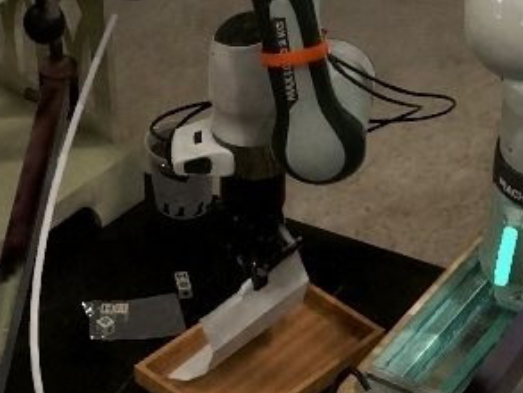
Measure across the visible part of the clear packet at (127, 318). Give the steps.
Real size ≈ 11.0 cm
Opposite edges: (91, 322), (182, 313)
Apparent size = √((182 − 91)² + (322 − 313)²) = 91 px
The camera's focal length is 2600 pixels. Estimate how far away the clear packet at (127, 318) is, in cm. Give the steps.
Depth = focal length × real size / apparent size = 2600 × 11.0 / 91 = 314.3 cm
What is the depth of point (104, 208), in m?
3.254
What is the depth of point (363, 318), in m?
3.114
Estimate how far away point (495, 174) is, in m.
2.590
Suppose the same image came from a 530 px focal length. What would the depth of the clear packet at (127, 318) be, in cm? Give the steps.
Depth = focal length × real size / apparent size = 530 × 11.0 / 91 = 64.1 cm
